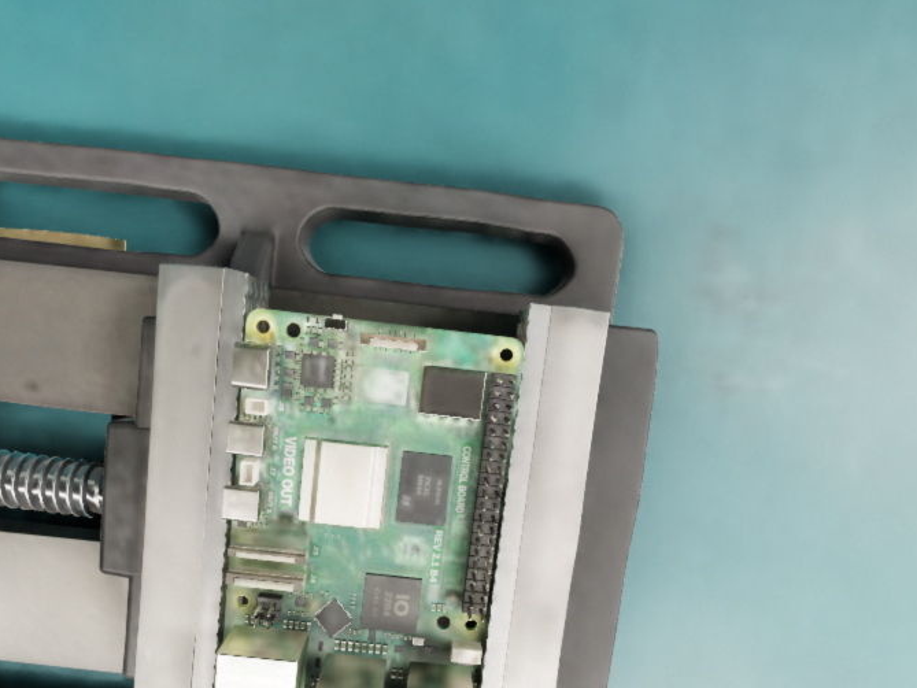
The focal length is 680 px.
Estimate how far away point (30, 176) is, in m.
0.18
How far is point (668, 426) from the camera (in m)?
0.20
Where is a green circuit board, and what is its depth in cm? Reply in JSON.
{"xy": [385, 539], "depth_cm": 14.3}
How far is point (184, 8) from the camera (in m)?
0.18
